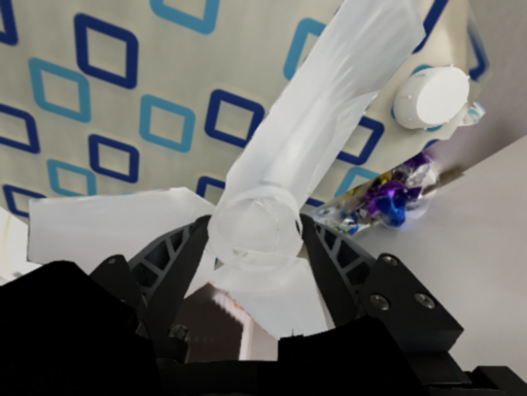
1. Before approaching the white cap, how far must I move horizontally and vertically to be lined up?
Right 137mm, then up 87mm.
2. In the approach direction, what's the distance between the fingertips and the white cap?
42mm.
